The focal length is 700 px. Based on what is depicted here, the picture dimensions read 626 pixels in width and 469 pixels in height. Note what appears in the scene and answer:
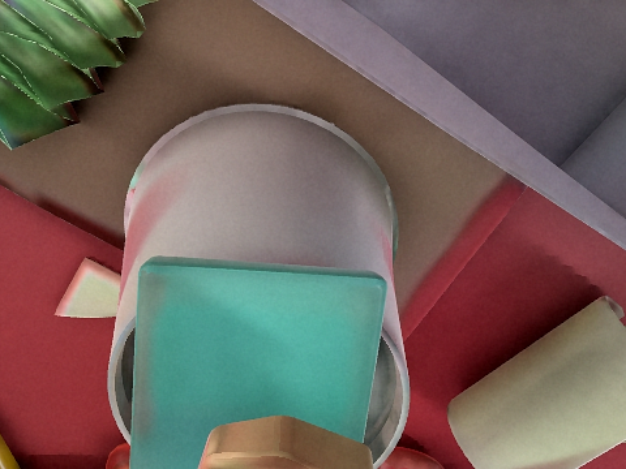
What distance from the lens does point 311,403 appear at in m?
0.116

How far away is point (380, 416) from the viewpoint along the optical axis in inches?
5.24

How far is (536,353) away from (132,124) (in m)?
0.128

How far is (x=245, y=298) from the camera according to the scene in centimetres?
10.6

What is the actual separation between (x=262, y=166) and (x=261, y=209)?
0.021 meters

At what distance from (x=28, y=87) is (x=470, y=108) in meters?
0.097

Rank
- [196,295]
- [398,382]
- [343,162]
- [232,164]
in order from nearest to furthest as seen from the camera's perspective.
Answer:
[196,295] < [398,382] < [232,164] < [343,162]

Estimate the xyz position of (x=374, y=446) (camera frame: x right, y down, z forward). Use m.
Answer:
(0.012, 0.040, 0.134)

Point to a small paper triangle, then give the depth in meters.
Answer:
(81,298), 0.208 meters

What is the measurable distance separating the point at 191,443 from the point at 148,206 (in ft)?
0.189

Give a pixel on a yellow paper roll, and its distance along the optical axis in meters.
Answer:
[534,425], 0.191 meters

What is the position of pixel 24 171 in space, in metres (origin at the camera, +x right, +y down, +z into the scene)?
(-0.080, -0.017, 0.190)

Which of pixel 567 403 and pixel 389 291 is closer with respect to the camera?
pixel 389 291

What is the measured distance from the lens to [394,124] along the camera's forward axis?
18.9 cm

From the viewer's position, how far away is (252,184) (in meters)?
0.142

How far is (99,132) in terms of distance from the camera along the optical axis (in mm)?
187

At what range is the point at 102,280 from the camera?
206 mm

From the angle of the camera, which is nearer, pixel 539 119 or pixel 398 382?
pixel 398 382

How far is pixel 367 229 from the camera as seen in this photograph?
149mm
